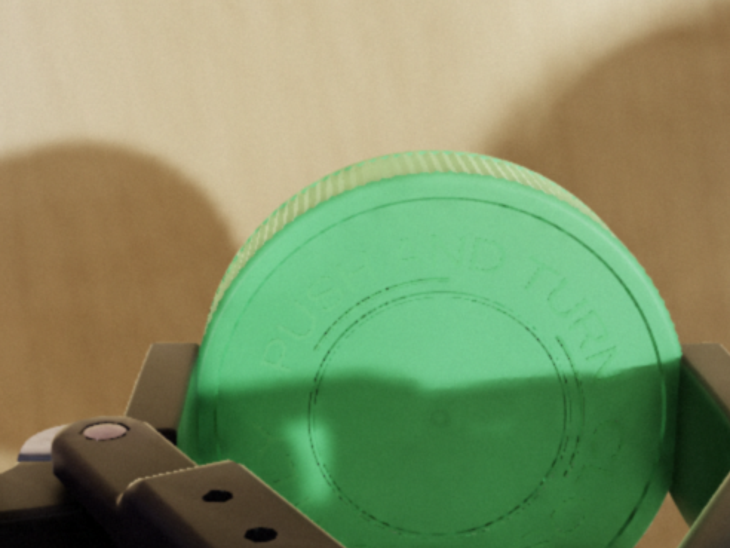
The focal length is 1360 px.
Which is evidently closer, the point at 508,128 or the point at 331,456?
the point at 331,456

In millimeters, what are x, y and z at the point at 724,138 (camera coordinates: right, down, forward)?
(81, -30, 309)

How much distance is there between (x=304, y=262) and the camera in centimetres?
18.5

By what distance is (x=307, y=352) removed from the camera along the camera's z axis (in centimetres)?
18.8

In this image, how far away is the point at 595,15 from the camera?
0.302 metres

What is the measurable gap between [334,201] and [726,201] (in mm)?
156

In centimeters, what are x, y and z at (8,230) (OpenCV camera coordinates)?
(-8.2, -1.0, 31.2)

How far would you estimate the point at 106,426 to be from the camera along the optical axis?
5.95 inches

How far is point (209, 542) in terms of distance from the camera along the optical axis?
0.116m

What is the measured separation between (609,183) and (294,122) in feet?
0.239

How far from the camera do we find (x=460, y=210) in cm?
18.4

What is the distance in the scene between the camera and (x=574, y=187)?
1.022 feet

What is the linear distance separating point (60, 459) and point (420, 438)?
0.061 m

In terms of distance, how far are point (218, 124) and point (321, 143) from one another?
0.023m

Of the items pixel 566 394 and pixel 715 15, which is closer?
pixel 566 394

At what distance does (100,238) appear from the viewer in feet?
1.026

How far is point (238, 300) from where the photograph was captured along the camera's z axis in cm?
18.6

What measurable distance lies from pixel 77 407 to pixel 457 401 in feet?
0.512

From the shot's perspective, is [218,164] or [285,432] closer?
[285,432]

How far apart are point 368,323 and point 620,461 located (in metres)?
0.041

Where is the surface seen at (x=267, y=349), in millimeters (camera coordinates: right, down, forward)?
(-13, 10, 188)
